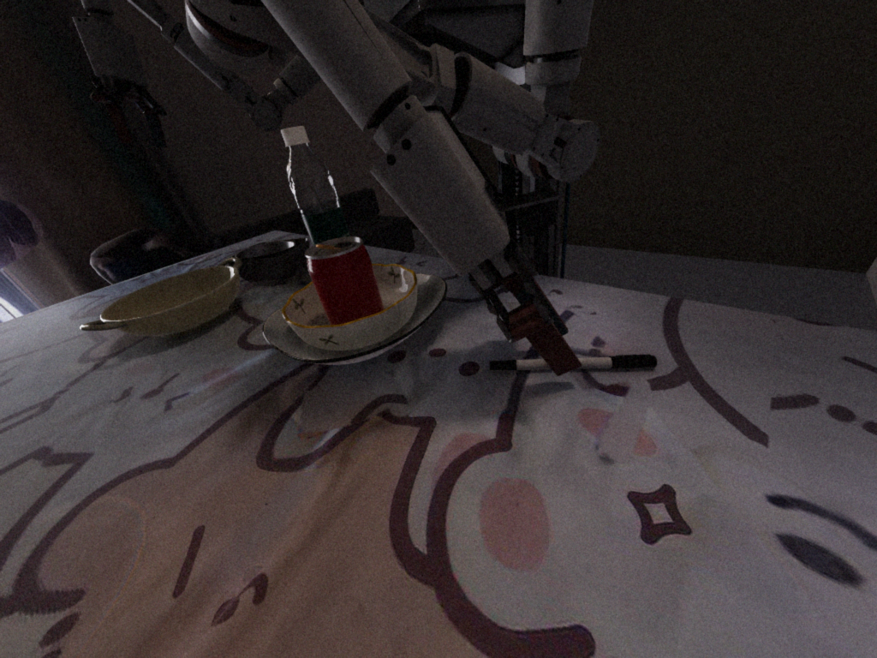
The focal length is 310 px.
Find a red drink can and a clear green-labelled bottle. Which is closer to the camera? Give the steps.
Red drink can: pixel (331, 262), depth ~ 29.6 cm
Clear green-labelled bottle: pixel (302, 166), depth ~ 41.9 cm
Comparison: 29.6 < 41.9
Closer: red drink can
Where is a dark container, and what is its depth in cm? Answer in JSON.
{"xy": [264, 274], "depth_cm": 56.6}
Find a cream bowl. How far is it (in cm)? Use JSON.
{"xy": [161, 313], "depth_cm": 39.3}
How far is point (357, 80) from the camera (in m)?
0.164
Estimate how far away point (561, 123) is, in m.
0.330
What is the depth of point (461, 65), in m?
0.253
